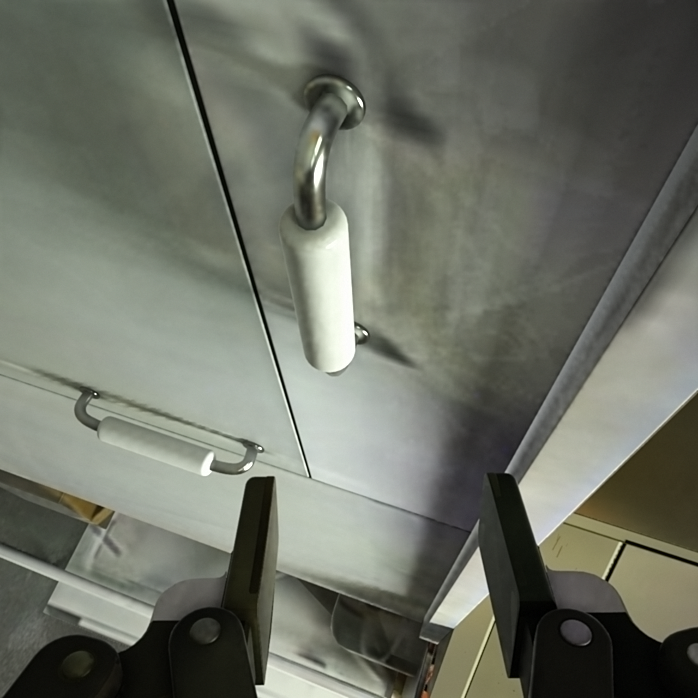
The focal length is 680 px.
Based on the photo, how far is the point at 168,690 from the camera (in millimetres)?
107

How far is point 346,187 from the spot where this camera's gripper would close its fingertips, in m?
0.09

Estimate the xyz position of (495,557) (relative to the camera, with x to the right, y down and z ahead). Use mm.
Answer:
(30, 43, 139)

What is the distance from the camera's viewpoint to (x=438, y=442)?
34.8 centimetres

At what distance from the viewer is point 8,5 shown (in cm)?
17.9

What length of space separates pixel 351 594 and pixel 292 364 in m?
0.77

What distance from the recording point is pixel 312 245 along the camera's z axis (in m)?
0.17

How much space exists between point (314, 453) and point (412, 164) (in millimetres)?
288

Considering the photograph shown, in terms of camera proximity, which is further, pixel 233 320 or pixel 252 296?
pixel 233 320

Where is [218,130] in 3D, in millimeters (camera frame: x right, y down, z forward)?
(-37, -62, 194)

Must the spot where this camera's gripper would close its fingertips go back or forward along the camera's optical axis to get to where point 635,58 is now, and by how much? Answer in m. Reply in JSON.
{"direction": "back", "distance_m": 0.024}

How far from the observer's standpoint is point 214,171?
21.2cm

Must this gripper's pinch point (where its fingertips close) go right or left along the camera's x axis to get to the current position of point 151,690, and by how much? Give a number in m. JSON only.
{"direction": "left", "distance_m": 0.038}

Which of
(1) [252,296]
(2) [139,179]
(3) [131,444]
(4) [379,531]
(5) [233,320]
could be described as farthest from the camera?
(4) [379,531]

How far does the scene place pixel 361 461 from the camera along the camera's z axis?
420 millimetres

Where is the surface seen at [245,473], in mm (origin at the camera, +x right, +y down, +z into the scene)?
(-85, 102, 557)

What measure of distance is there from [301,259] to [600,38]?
3.36 inches

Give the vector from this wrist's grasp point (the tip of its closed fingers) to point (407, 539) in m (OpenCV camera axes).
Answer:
(0.041, 0.122, 0.406)

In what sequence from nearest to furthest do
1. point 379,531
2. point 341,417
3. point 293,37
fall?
point 293,37 → point 341,417 → point 379,531

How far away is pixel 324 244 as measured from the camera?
17.5cm

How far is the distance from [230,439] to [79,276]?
0.19 meters

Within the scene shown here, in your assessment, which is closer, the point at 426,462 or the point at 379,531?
the point at 426,462

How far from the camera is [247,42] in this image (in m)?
0.16

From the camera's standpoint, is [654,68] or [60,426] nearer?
[654,68]

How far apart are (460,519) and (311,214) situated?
336mm

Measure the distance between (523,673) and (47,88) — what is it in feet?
0.66

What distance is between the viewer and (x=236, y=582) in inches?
4.82
